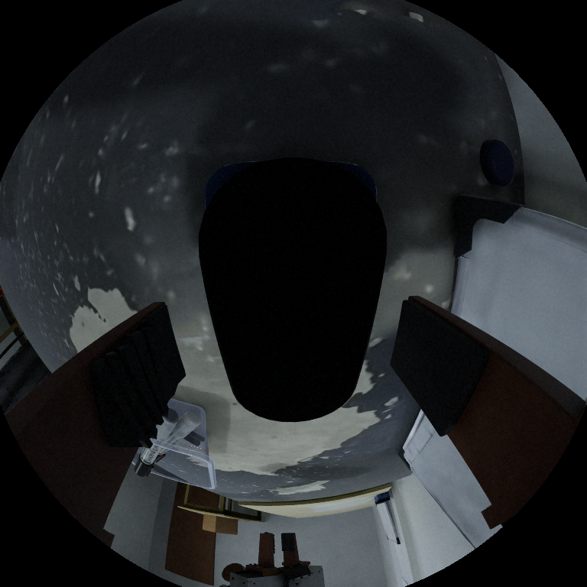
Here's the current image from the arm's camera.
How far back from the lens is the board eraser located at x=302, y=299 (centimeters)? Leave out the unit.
6.7
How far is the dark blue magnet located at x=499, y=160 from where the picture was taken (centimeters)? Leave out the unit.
7.2
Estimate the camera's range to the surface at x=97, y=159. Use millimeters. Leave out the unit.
73
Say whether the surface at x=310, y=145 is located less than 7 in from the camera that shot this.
yes
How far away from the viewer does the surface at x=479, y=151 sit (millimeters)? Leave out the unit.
81
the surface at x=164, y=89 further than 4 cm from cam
yes
